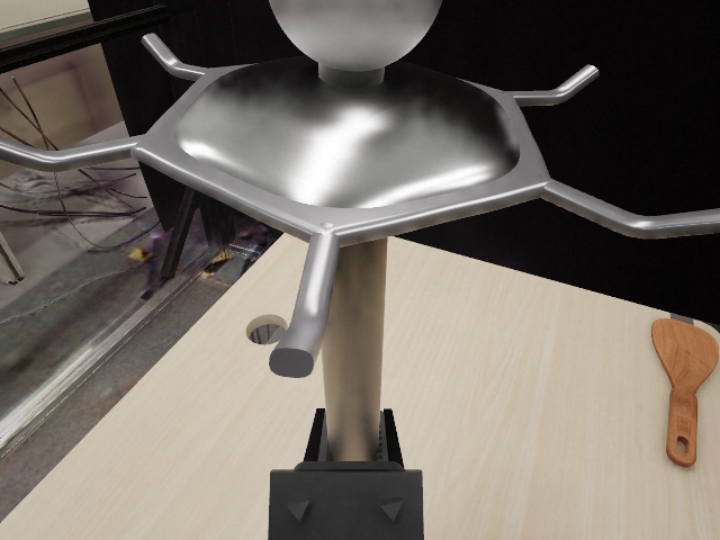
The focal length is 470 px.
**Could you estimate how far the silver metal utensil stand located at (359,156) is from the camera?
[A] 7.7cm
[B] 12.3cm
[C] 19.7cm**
[A] 7.7cm

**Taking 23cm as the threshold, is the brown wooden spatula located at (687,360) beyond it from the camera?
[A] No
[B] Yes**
[B] Yes

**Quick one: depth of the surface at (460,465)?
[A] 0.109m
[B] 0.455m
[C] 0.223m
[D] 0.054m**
[B] 0.455m

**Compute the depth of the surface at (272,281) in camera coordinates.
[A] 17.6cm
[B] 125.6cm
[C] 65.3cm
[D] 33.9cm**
[C] 65.3cm

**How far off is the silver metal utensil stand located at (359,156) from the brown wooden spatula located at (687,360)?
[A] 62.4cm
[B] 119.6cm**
[A] 62.4cm

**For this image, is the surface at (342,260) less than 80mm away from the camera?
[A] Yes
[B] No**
[B] No

